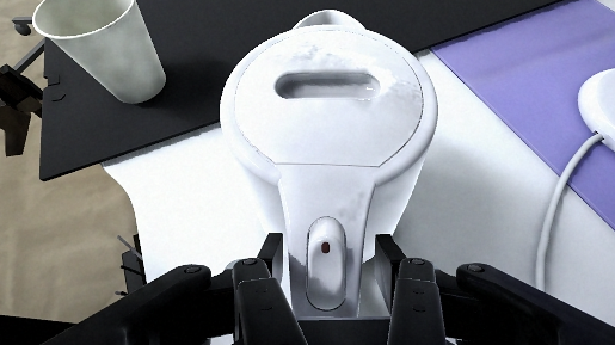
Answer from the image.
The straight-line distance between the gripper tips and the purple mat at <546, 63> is 39.3 cm.
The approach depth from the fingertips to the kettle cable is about 10.9 cm.
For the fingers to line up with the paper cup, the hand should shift 19.4 cm to the left.
